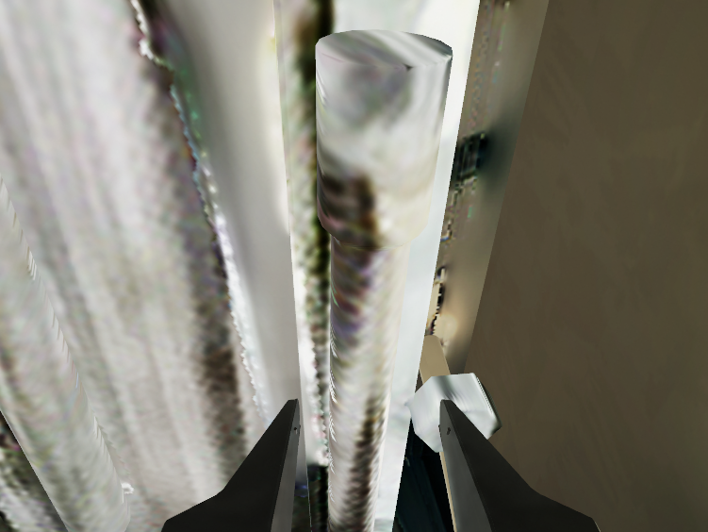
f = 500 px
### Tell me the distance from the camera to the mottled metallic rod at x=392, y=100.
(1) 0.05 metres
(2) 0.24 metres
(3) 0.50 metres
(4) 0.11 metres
(1)

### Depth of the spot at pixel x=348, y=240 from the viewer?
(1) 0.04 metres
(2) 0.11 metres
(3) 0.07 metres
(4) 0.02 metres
(3)

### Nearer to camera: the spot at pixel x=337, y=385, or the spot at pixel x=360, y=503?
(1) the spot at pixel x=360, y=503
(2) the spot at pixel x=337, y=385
(2)

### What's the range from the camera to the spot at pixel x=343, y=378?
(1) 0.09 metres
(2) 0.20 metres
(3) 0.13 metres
(1)

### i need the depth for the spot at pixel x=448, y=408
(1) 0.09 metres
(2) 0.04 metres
(1)

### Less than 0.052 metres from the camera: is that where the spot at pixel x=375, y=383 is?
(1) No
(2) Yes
(1)

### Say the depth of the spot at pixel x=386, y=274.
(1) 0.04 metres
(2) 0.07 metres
(2)

